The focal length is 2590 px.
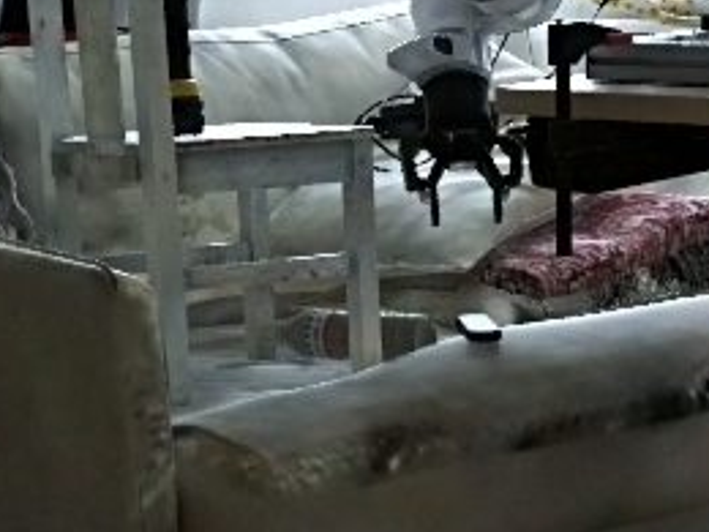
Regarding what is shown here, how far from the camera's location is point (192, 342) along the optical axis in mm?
3354

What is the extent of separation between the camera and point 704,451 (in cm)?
293.2

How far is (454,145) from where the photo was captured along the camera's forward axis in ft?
9.716

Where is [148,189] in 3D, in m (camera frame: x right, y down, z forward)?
(-0.223, -0.083, 2.799)

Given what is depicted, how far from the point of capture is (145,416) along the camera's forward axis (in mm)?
2567

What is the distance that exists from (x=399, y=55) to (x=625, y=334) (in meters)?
0.405

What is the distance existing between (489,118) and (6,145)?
1.952 ft

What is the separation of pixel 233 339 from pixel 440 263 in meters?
0.373

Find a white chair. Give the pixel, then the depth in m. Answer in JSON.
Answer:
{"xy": [143, 156], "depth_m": 2.801}

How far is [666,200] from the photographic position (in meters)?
3.324

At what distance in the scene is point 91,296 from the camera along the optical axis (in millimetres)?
2541

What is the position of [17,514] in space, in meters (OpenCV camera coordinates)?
(-0.357, 0.263, 2.725)

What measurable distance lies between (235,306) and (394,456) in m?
0.911

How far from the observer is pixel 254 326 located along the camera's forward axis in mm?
3150

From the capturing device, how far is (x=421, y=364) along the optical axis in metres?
2.797
